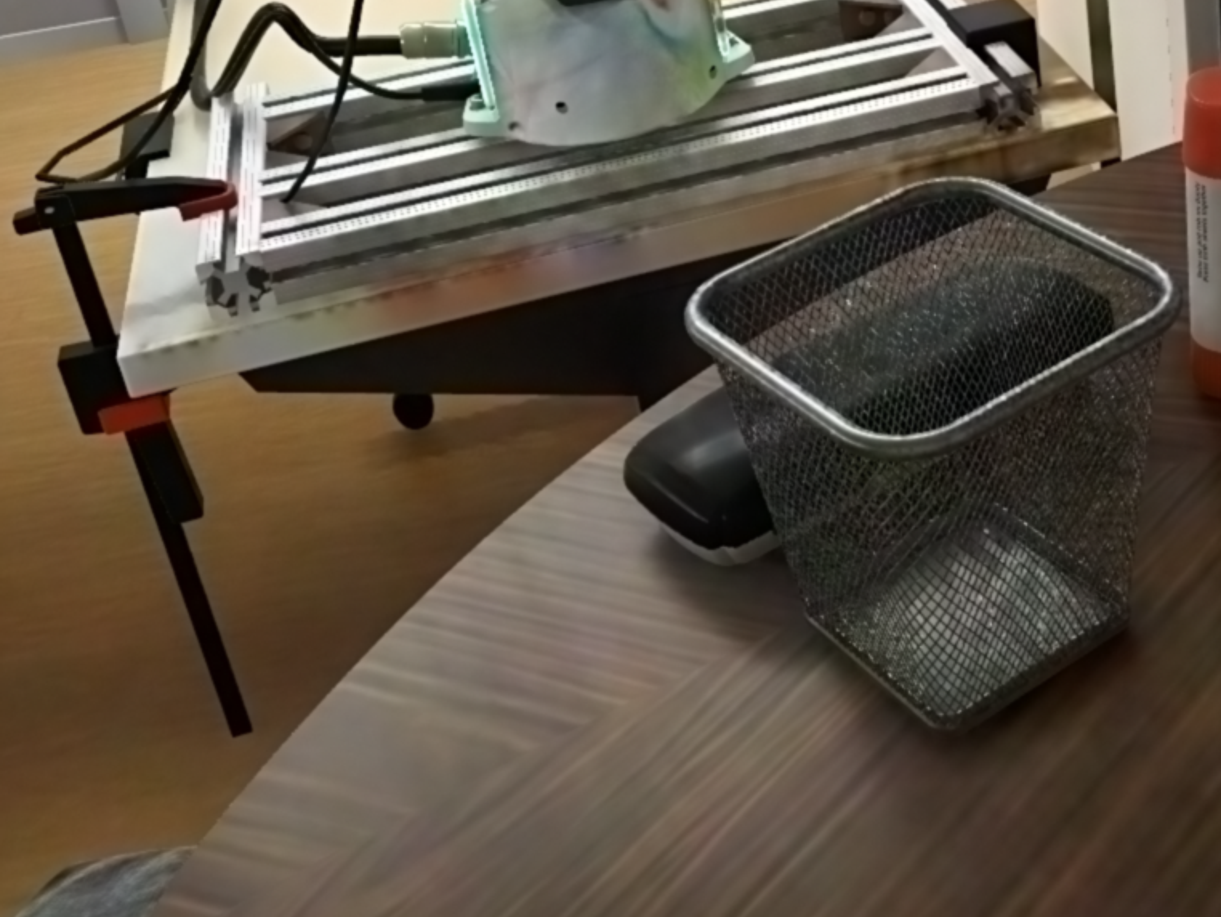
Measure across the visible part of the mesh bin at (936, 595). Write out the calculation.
Actual span ≈ 13.3 cm
Edges: (887, 194), (1077, 658)
Apparent span = √((1077 − 887)² + (658 − 194)²) = 501 px
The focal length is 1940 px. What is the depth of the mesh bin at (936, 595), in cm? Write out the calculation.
Distance = focal length × actual span / apparent span = 1940 × 13.3 / 501 = 51.5 cm
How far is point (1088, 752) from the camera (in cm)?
48.8
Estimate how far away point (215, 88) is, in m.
1.347
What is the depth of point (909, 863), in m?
0.464
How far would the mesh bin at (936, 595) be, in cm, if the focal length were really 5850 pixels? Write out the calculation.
Distance = focal length × actual span / apparent span = 5850 × 13.3 / 501 = 155.3 cm
